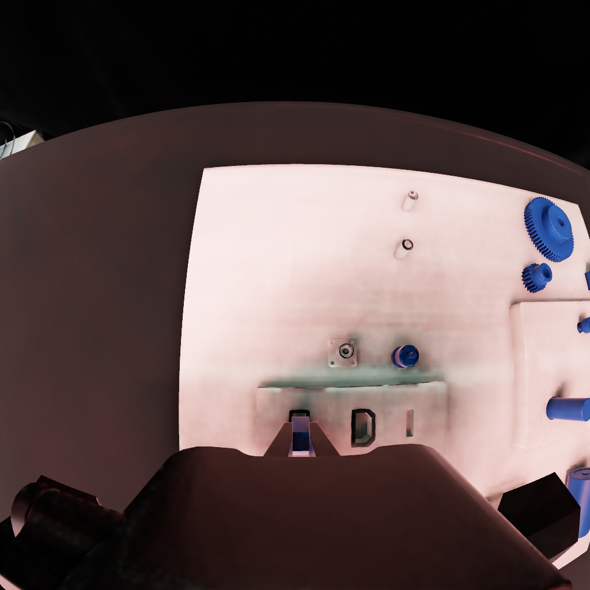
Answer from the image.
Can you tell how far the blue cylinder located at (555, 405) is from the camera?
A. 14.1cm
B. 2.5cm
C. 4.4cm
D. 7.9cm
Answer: A
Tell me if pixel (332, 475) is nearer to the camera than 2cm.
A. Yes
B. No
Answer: B
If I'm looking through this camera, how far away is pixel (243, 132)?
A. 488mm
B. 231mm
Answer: B
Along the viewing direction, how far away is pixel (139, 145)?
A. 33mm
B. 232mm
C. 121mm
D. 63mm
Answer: B
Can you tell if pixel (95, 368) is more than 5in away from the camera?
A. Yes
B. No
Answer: A
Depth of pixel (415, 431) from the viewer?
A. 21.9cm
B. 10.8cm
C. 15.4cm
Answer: C
